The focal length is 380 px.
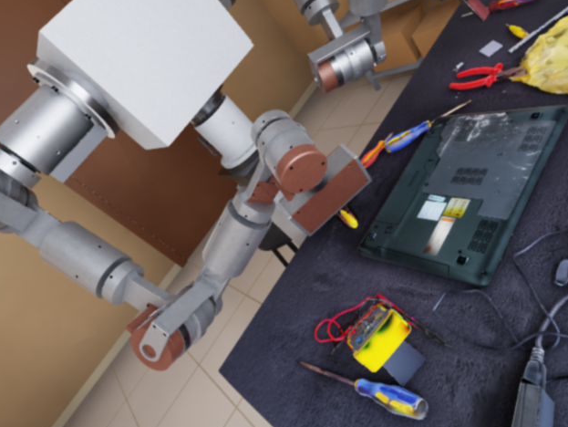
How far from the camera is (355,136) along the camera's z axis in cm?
255.3

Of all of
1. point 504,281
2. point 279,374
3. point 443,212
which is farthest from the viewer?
point 279,374

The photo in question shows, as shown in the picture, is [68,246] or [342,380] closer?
[342,380]

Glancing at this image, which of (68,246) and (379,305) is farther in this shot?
(68,246)

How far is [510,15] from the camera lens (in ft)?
2.94

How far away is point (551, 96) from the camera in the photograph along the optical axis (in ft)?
2.18

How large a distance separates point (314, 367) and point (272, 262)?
5.413ft

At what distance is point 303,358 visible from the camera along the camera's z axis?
25.71 inches

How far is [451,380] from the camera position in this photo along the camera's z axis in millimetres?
479

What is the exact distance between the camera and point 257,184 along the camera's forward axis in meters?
0.53

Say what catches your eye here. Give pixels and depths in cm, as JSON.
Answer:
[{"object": "laptop", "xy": [451, 230], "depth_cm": 58.9}, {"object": "long power adapter", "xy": [539, 415], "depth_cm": 37.2}, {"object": "blue screwdriver", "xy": [400, 400], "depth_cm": 47.3}, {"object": "multimeter", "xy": [387, 336], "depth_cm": 46.3}]

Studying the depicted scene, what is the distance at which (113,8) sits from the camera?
64.5cm

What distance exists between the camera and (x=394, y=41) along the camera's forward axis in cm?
235.2

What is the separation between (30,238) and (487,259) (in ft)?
2.38

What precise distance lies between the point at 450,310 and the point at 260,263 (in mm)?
1848

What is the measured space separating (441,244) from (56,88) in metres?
0.66

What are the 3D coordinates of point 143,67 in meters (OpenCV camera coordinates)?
(-0.248, -0.259, 0.681)

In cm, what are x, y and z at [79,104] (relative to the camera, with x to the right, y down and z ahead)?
(-34.0, -18.2, 64.0)
